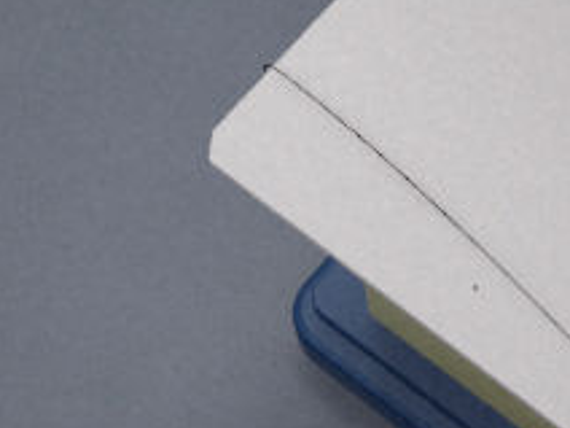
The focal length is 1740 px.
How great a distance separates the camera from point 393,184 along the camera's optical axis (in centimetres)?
188.1

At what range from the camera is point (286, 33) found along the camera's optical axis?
2.87m

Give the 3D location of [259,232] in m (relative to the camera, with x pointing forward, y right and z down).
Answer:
(2.723, -0.040, 0.029)

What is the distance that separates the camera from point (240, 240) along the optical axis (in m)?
2.72

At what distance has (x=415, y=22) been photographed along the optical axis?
1961 mm

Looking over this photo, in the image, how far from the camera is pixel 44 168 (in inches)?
110.83

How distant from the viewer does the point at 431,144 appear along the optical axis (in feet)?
6.22

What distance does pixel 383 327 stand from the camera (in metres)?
2.47

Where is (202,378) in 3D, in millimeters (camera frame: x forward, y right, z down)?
(2629, -124, 249)

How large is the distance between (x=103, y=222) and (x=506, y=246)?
1.06 m

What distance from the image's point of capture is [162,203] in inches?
108.82

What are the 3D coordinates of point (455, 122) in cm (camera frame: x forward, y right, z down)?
(190.5, 18.5, -9.9)

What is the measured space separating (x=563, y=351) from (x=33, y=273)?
1.17 m

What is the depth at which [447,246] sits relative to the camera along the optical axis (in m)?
1.84

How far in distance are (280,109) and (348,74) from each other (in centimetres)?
8.5
